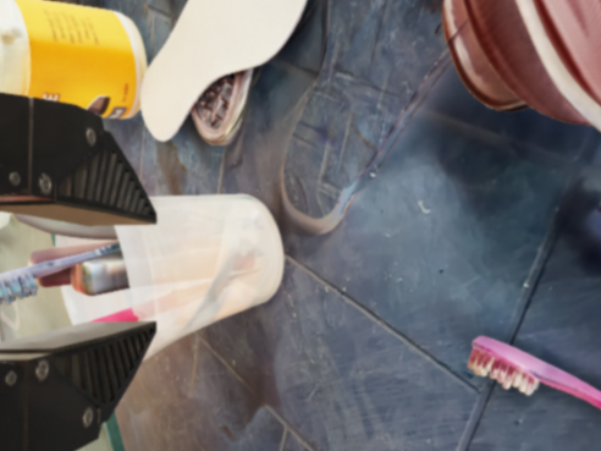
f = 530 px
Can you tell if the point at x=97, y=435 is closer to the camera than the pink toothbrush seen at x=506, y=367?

Yes.

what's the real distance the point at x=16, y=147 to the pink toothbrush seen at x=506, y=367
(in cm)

~21.8 cm.

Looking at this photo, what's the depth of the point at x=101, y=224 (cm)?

~20.2 cm.

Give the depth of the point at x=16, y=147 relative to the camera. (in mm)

~127 mm.

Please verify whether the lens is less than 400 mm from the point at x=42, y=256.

Yes.

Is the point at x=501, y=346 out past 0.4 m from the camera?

No.

